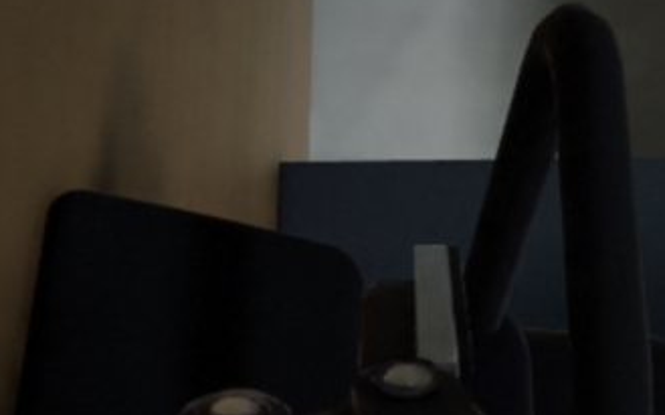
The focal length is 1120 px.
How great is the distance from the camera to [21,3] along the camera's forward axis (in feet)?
0.792

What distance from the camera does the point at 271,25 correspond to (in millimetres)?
610

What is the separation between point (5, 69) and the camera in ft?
0.761

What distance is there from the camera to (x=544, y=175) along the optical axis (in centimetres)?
26.8

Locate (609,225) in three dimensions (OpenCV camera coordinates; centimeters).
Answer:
(4.9, 0.3, 20.0)

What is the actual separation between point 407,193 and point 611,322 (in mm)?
424

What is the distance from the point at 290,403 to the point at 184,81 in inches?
6.84

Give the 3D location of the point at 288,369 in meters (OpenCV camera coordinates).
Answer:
(-0.010, 0.037, 0.259)

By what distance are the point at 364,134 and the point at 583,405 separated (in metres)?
0.627

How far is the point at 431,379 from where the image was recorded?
0.121m

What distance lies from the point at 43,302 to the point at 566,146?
11.5 centimetres

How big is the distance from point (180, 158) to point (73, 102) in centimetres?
11.6

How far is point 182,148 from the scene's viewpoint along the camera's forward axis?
39.4cm

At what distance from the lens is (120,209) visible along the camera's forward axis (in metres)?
0.257

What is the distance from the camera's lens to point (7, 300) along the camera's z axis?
23.2 centimetres

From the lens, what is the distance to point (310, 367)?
0.261 metres

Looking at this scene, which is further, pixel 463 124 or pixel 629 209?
pixel 463 124

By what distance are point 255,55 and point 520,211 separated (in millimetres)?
301

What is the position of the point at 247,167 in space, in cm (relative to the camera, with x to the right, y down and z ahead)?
(-4.0, -1.9, 52.8)
